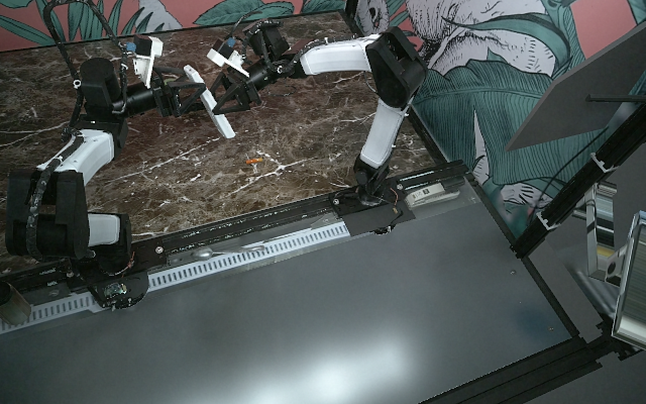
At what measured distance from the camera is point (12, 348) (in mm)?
928

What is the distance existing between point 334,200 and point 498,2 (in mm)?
580

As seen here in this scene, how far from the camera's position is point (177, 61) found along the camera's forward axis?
4.708 feet

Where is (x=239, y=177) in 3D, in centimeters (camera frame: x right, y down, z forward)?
(-20.9, -6.2, 123.0)

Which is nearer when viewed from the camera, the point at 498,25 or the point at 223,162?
the point at 498,25

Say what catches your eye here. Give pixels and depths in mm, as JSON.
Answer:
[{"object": "white remote control", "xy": [208, 97], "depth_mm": 1028}, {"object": "jar", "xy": [19, 314], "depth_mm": 931}, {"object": "silver spoon", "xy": [201, 253], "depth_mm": 1079}]

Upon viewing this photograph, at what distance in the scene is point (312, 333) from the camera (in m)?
1.023

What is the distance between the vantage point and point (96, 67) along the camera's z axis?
2.818 feet

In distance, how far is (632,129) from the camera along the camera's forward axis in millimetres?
845

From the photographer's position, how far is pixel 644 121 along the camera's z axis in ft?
2.697

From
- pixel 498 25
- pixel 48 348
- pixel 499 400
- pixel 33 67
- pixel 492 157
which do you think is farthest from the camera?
pixel 33 67

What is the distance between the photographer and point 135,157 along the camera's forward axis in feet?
4.008

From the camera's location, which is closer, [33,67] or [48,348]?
[48,348]

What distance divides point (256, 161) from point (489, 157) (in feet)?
1.952

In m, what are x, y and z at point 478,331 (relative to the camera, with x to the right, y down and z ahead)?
(0.343, 0.285, 1.076)

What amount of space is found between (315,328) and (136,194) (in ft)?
1.734

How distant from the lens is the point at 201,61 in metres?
1.449

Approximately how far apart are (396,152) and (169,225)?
2.064ft
